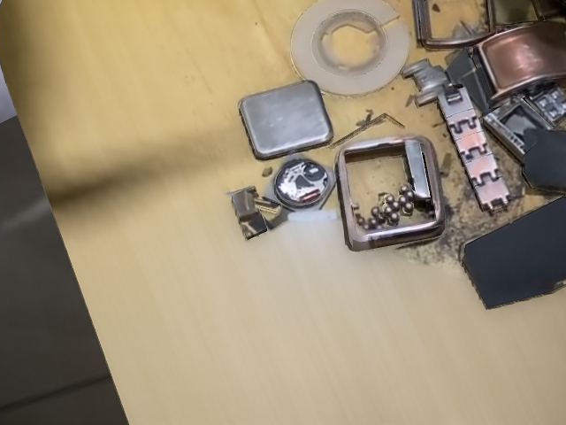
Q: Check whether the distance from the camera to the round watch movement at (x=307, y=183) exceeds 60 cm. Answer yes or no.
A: Yes
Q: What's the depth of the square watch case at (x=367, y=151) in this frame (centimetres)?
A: 110.2 cm
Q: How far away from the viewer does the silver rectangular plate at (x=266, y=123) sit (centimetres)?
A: 111.5 cm
